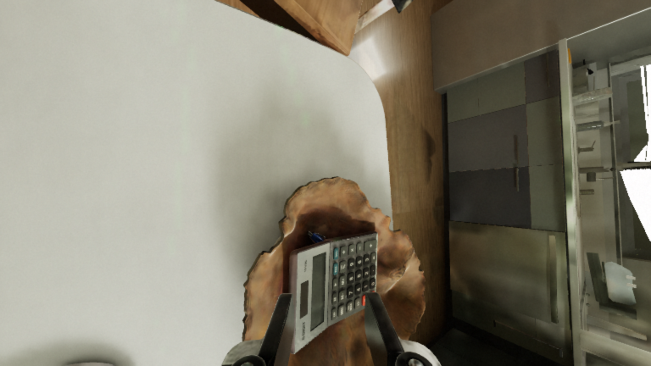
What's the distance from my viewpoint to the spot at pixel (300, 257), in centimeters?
20.4 centimeters

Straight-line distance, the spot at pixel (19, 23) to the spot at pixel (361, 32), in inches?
66.3 inches

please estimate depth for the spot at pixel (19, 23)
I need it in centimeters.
13.8 centimeters

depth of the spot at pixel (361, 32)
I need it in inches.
57.0 inches

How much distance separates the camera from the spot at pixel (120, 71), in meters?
0.167 meters

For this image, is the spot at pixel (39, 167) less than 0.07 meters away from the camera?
nope

